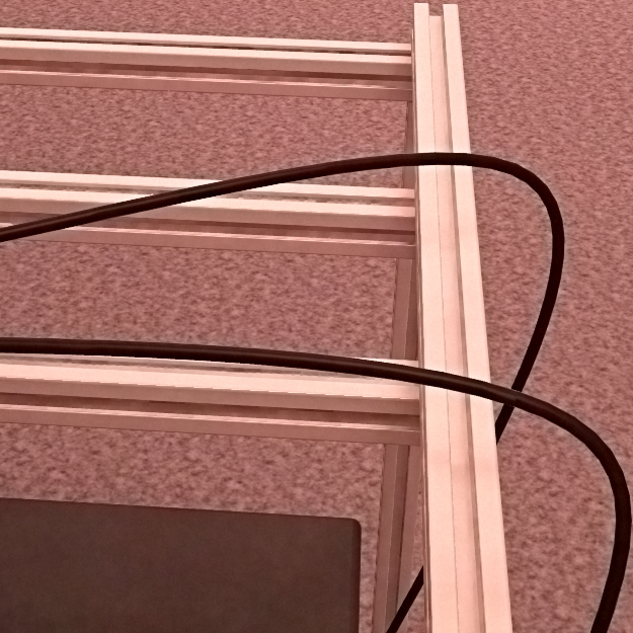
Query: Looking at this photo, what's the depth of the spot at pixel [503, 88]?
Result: approx. 1.94 m
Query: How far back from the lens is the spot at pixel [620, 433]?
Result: approx. 1.40 m
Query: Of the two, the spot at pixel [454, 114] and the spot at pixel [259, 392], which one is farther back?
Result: the spot at pixel [454, 114]
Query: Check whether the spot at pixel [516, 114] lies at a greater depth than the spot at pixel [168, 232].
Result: yes
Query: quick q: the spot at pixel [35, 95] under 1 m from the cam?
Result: no
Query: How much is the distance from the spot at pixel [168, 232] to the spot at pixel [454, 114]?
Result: approx. 0.12 m
